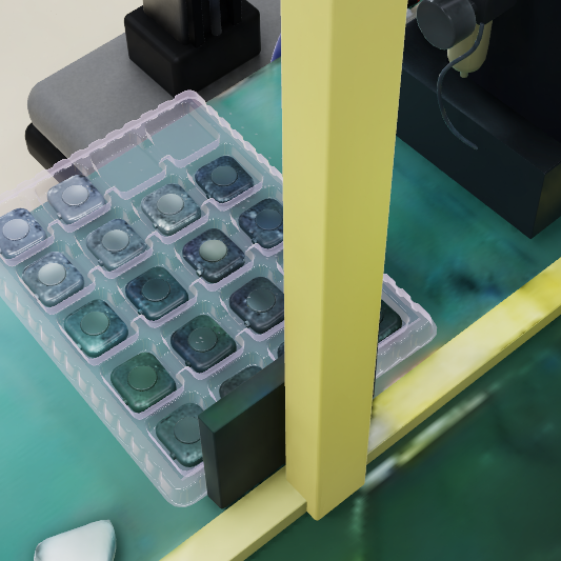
- what depth is the watch case @ (203, 358) at
Options: 53.5 centimetres | 360.9 centimetres | 101.0 centimetres | 190.9 centimetres
- 101.0 centimetres
- Is the spot at (372, 331) further away from the camera than the spot at (518, 261)?
Options: Yes | No
- No
- how far between the watch case @ (203, 358) and the spot at (155, 197)
Options: 3.5 centimetres | 5.8 centimetres | 9.8 centimetres | 16.6 centimetres
- 16.6 centimetres
- Is the camera more than 200 centimetres away from the spot at (420, 178)?
Options: No | Yes
- No
- Between the spot at (518, 261) and the spot at (420, 178), what's the distance?
Options: 2.6 centimetres | 11.4 centimetres | 5.4 centimetres
- 11.4 centimetres
